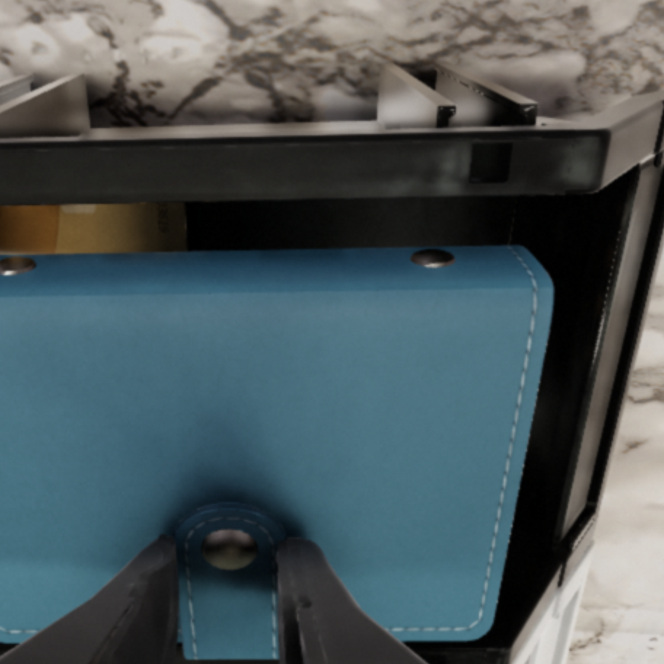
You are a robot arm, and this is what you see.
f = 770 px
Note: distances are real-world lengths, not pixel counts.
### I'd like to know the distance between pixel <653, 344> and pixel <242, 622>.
approximately 15.0 cm

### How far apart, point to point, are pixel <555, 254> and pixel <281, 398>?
approximately 10.2 cm

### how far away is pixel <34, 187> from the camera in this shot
approximately 12.4 cm

